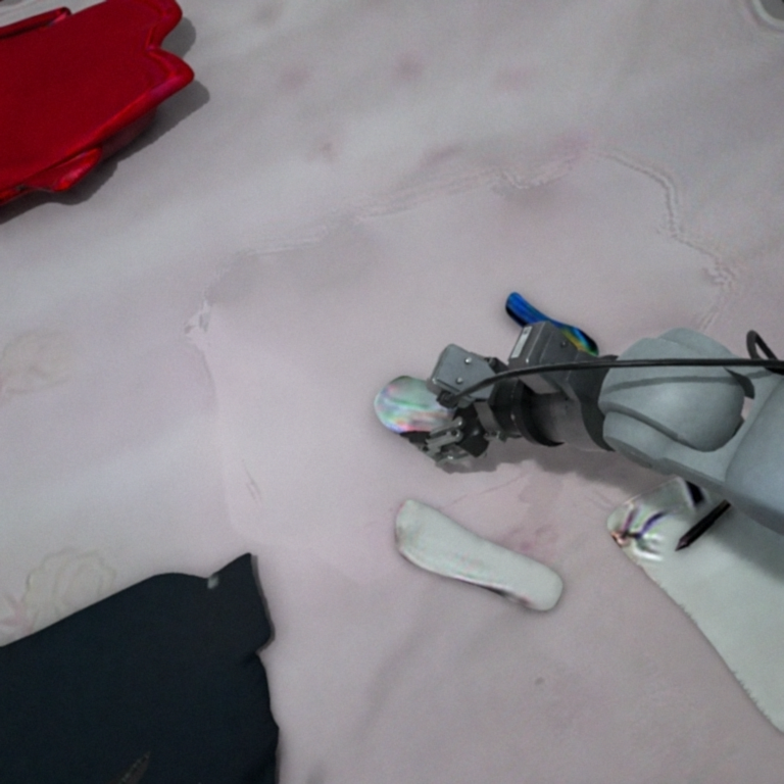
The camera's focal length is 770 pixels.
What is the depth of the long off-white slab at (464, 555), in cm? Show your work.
Real size ≈ 16.8 cm
Endpoints: (396, 522), (557, 602)
Size in the image = √((557 - 396)² + (602 - 522)²) = 180 px
Distance = focal length × real size / size in the image = 770 × 16.8 / 180 = 71.9 cm
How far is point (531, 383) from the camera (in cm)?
58.2
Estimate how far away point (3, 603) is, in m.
0.745
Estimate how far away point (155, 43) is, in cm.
101.4
